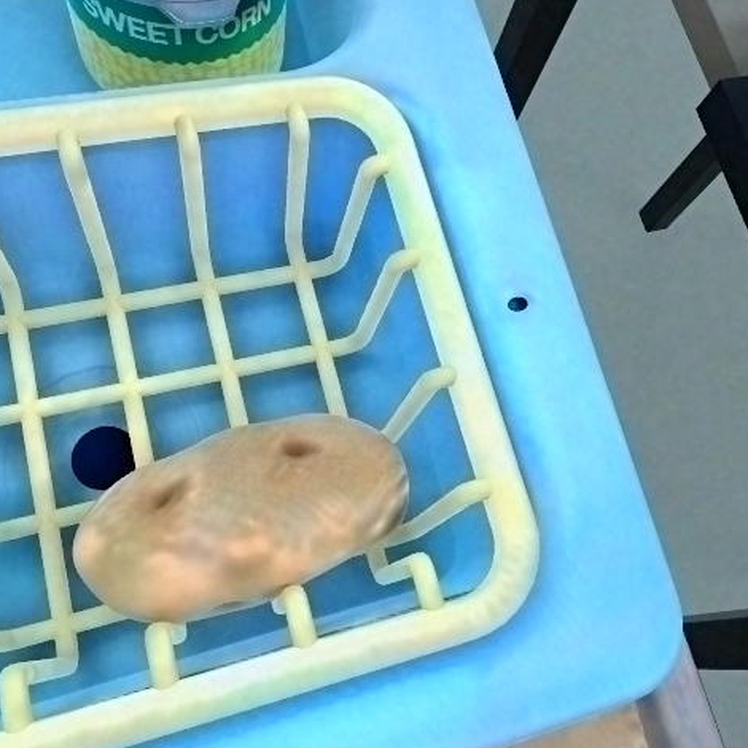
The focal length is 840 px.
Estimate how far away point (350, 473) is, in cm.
17.2
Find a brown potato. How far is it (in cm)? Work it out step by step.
Position in the image: (317, 514)
Opposite edges: (87, 587), (396, 448)
Size in pixels = √((396 − 87)² + (587 − 448)²) = 339 px
True size ≈ 6.7 cm
Depth = focal length × true size / size in pixels = 840 × 6.7 / 339 = 16.6 cm
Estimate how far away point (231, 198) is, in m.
0.23
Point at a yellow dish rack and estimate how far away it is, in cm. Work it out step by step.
Position in the image: (102, 124)
Opposite edges: (111, 99), (183, 728)
Size in pixels = √((183 − 111)² + (728 − 99)²) = 633 px
True size ≈ 12.8 cm
Depth = focal length × true size / size in pixels = 840 × 12.8 / 633 = 17.0 cm
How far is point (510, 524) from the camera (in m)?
0.17
